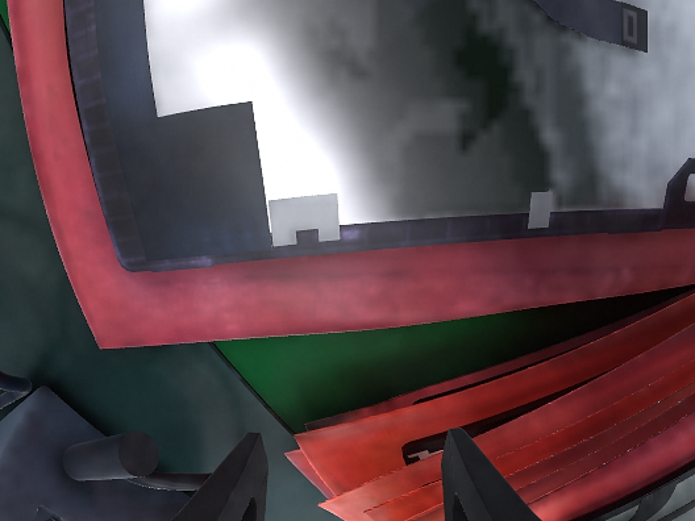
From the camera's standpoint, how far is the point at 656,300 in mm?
161

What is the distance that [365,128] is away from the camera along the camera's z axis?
0.113 metres

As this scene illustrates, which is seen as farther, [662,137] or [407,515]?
[407,515]

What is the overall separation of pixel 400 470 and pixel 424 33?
0.147 m

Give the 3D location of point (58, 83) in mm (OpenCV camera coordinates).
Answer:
(-91, -56, 102)

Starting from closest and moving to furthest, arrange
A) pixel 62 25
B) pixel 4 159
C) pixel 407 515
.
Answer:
pixel 62 25 < pixel 4 159 < pixel 407 515

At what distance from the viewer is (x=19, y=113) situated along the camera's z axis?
108mm

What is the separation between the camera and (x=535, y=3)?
9.6 centimetres

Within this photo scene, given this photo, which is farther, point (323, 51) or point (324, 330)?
point (324, 330)

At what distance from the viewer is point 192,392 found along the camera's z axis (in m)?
0.165

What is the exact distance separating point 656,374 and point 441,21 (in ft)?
0.517

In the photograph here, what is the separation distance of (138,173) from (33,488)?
0.137 meters

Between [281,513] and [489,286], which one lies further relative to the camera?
[281,513]

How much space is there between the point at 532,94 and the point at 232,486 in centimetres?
12.5

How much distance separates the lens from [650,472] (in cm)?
11.2

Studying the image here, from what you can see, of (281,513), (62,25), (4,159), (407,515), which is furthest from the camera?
(281,513)

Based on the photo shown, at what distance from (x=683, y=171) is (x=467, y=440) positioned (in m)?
0.131

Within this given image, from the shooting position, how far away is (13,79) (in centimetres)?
10.2

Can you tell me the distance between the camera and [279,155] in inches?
4.55

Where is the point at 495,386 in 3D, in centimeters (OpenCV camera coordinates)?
(5.5, 4.6, 14.3)

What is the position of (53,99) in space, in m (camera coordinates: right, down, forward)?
(-0.094, -0.052, 0.104)

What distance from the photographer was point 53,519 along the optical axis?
0.145 metres

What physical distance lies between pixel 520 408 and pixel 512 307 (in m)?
0.042
